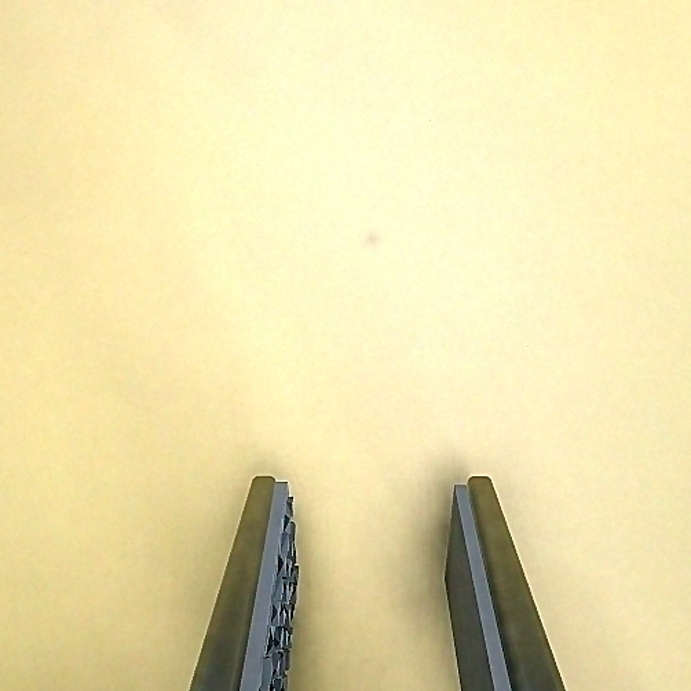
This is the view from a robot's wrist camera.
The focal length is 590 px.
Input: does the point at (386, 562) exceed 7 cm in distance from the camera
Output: Yes
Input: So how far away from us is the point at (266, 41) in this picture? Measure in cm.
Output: 11 cm
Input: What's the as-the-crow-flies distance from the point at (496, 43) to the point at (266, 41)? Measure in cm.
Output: 4 cm
